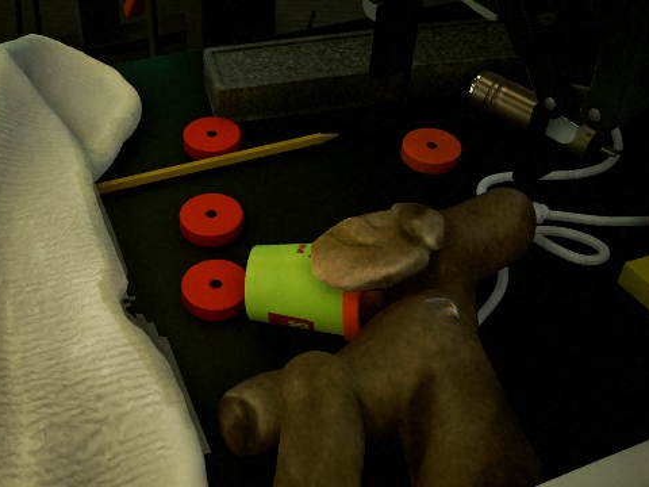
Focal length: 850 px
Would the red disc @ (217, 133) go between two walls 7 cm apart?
Yes.
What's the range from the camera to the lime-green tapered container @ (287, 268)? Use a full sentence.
In camera coordinates, the lime-green tapered container @ (287, 268) has a depth of 40.3 cm.
